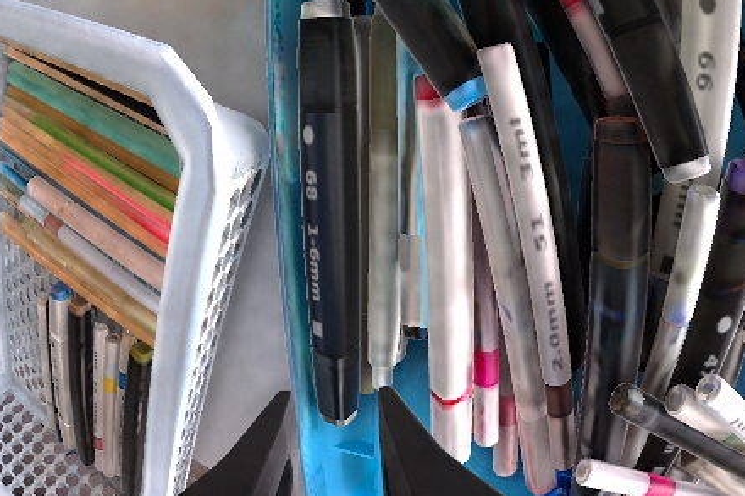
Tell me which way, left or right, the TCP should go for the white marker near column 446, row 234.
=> Right
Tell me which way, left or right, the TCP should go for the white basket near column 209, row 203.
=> Left
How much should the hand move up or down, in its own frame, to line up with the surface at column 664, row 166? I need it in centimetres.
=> 5.6 centimetres up
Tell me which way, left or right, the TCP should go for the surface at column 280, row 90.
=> Left
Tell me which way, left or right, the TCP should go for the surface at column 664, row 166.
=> Right
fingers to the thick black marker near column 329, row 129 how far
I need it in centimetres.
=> 8.0 centimetres
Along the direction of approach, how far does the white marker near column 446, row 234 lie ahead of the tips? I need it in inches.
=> 1.6 inches
